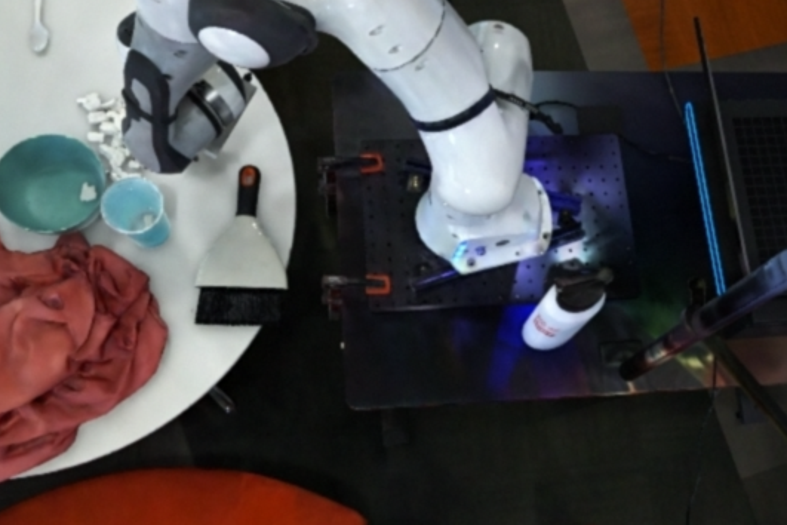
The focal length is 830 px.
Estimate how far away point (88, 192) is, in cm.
139.5
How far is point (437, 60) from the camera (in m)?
0.870
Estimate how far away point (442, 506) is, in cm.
209.1
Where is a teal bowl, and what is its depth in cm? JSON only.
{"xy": [18, 184], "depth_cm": 137.4}
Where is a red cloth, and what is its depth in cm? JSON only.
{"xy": [51, 350], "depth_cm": 125.0}
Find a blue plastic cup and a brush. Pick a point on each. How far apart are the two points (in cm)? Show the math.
Blue plastic cup: pixel (123, 199), depth ≈ 134.0 cm
Brush: pixel (240, 267), depth ≈ 138.1 cm
Gap across the image ≈ 20.7 cm
Depth gap = 138.1 − 134.0 = 4.1 cm
Straight-line distance = √(gap across the image² + depth gap²) = √(20.7² + 4.1²) = 21.1 cm
